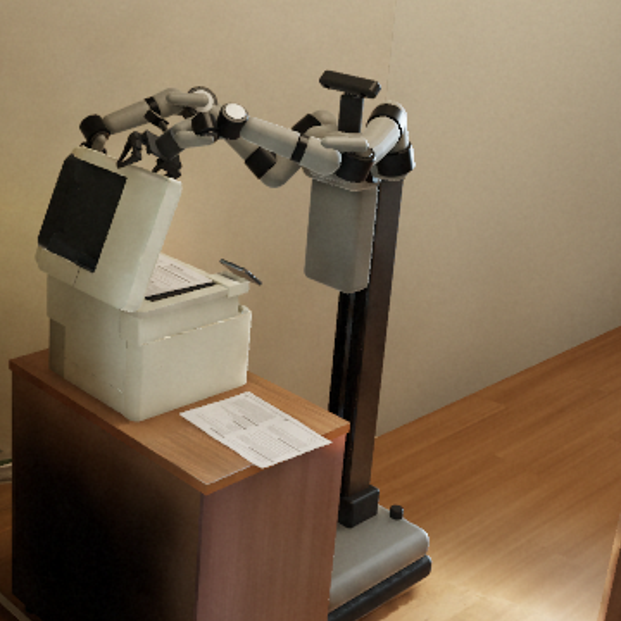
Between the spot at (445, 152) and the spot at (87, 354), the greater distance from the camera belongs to the spot at (445, 152).
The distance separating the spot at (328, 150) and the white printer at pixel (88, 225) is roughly 0.59 m.
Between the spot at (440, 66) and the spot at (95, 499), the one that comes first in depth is the spot at (95, 499).
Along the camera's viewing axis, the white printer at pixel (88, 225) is 2.50 m out.
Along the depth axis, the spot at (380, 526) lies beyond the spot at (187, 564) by 0.80 m.
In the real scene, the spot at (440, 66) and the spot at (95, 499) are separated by 1.92 m, point to point.
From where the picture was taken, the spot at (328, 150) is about 2.35 m away.
